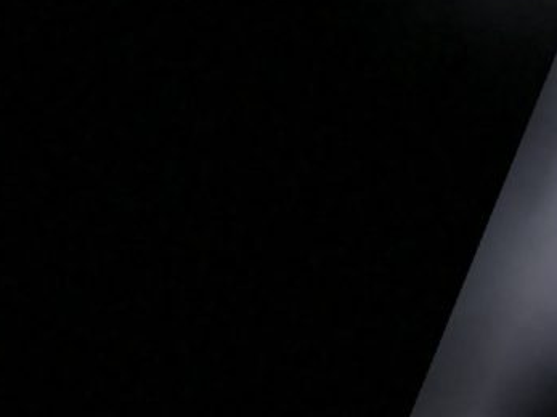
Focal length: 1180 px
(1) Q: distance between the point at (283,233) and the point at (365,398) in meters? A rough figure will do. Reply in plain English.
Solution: approx 0.6 metres
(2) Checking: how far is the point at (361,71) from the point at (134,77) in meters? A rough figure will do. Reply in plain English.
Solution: Straight line: 0.6 metres.
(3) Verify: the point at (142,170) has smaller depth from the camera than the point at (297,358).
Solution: yes
